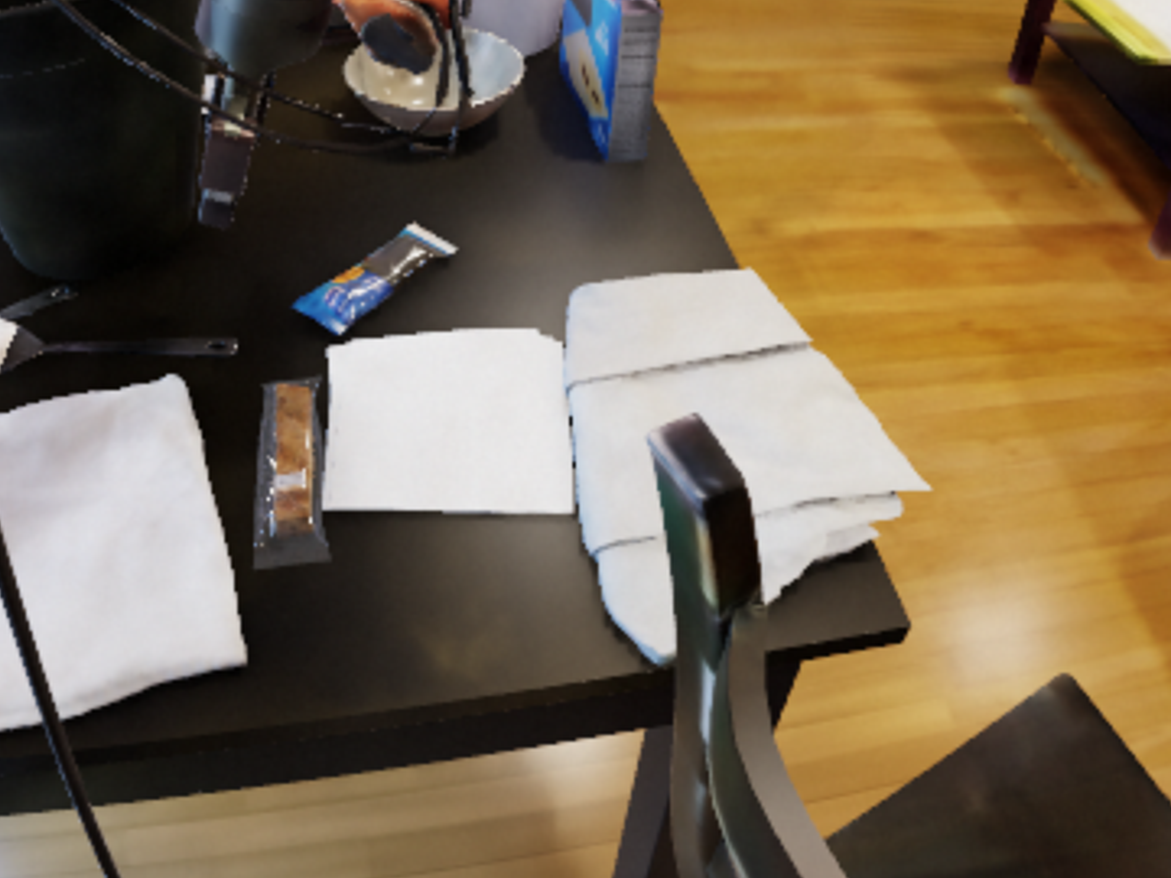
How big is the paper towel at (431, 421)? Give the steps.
Real size ≈ 16.7 cm
Opposite edges: (329, 421), (569, 421)
Size in pixels = 569 − 329 = 240 px
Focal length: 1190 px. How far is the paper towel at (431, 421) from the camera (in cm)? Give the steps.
Depth = focal length × real size ÷ size in pixels = 1190 × 16.7 ÷ 240 = 82.8 cm
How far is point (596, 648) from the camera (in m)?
0.71
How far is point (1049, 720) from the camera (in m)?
1.05
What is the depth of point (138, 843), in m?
1.37
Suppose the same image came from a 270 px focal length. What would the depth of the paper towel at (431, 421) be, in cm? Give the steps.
Depth = focal length × real size ÷ size in pixels = 270 × 16.7 ÷ 240 = 18.8 cm
